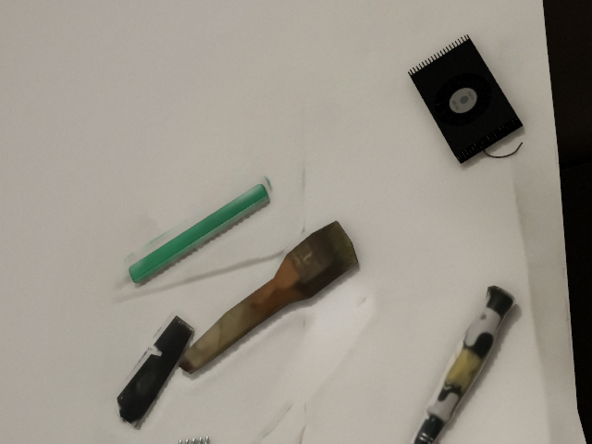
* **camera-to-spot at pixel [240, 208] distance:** 1.30 meters.
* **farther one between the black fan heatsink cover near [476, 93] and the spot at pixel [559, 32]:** The spot at pixel [559, 32].
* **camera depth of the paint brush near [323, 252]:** 1.24 meters.
